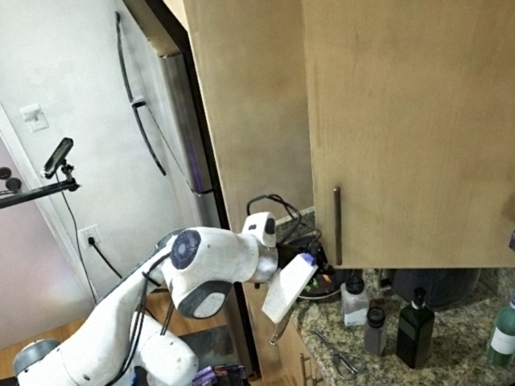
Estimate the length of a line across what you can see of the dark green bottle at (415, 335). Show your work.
Actual size ≈ 9.4 cm
Opposite edges: (397, 333), (432, 337)
Apparent size = sqrt((432 - 397)^2 + (337 - 333)^2) = 35 px
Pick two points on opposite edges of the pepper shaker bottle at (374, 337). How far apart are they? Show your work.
Actual size ≈ 6.6 cm
Opposite edges: (363, 337), (386, 338)
Apparent size = sqrt((386 - 363)^2 + (338 - 337)^2) = 23 px
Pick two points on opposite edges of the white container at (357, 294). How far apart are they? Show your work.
Actual size ≈ 8.4 cm
Opposite edges: (341, 301), (369, 300)
Apparent size = sqrt((369 - 341)^2 + (301 - 300)^2) = 28 px
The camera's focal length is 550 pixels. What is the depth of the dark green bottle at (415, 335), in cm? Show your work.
Distance from the camera = focal length * actual size / apparent size = 550 * 9.4 / 35 = 147.7 cm
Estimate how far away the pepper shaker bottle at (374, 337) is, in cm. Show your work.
Distance from the camera = focal length * actual size / apparent size = 550 * 6.6 / 23 = 157.8 cm
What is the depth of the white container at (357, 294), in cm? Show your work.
Distance from the camera = focal length * actual size / apparent size = 550 * 8.4 / 28 = 165.0 cm
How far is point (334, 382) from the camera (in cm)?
159.9
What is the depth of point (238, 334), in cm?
232.7
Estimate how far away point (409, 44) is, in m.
0.799
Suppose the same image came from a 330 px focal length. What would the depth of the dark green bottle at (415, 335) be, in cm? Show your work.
Distance from the camera = focal length * actual size / apparent size = 330 * 9.4 / 35 = 88.6 cm
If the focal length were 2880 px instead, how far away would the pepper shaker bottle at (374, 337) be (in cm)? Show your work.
Distance from the camera = focal length * actual size / apparent size = 2880 * 6.6 / 23 = 826.4 cm
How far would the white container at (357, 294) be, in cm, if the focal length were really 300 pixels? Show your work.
Distance from the camera = focal length * actual size / apparent size = 300 * 8.4 / 28 = 90.0 cm
